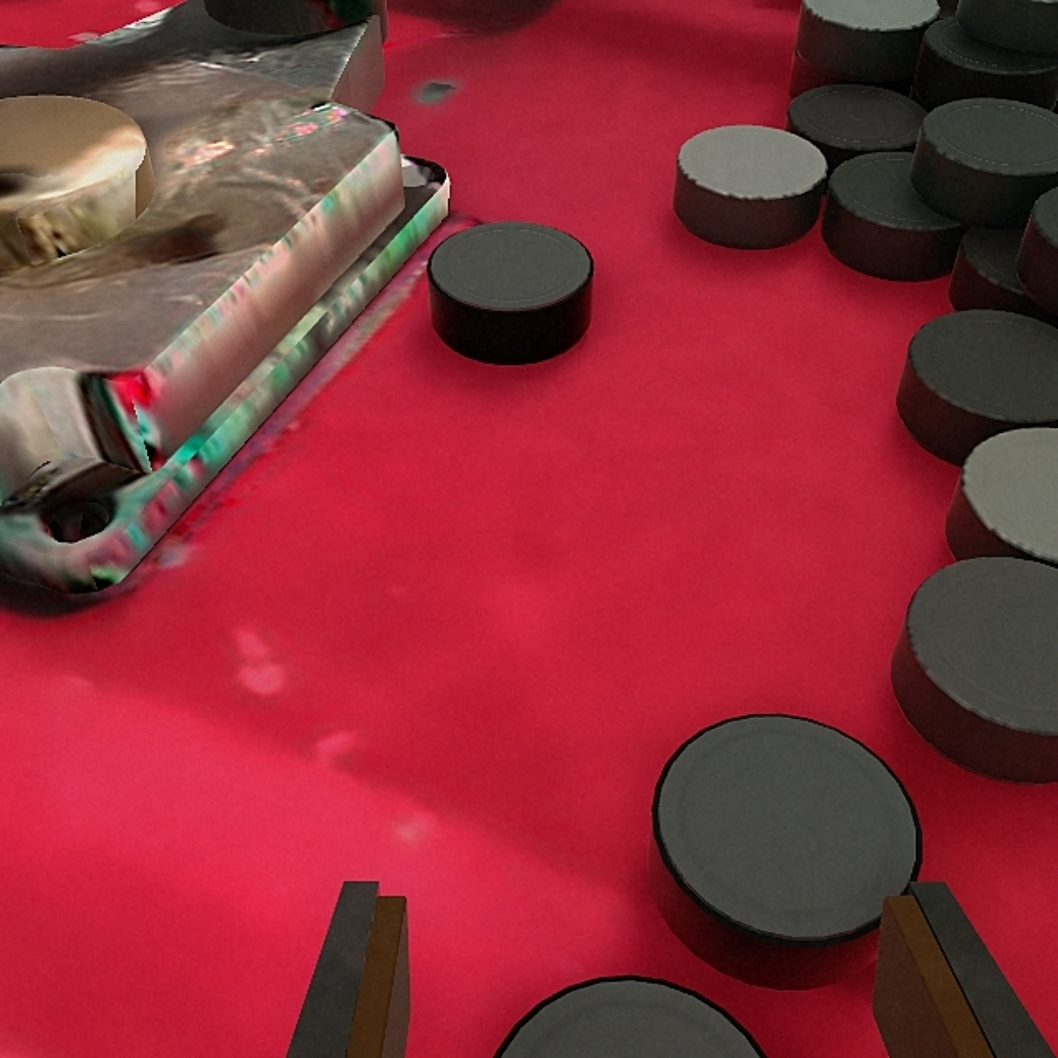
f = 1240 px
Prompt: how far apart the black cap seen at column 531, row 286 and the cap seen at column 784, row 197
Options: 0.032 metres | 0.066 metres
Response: 0.066 metres

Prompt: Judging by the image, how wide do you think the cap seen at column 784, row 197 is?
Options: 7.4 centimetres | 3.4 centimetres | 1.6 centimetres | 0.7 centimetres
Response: 3.4 centimetres

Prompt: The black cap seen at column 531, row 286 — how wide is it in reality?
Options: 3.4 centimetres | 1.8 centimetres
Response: 3.4 centimetres

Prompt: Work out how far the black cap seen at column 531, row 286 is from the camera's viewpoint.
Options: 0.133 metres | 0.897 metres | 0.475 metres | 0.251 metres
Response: 0.251 metres

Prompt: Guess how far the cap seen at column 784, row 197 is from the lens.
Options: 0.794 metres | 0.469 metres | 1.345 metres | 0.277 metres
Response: 0.277 metres

